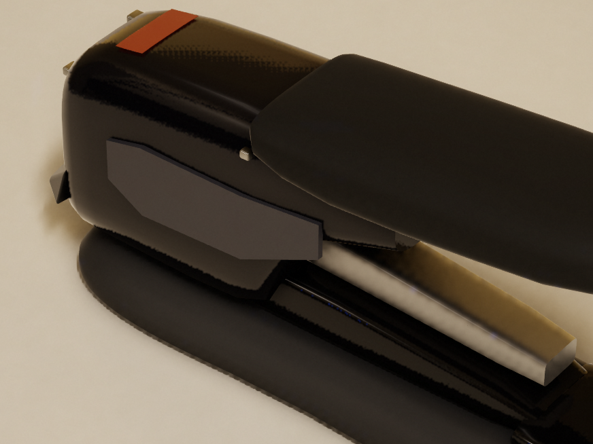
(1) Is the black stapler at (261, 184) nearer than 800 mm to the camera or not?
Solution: yes
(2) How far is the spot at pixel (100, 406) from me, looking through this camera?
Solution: about 464 mm
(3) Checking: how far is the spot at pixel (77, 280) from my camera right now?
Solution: about 491 mm
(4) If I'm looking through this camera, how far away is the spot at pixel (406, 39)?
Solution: about 556 mm
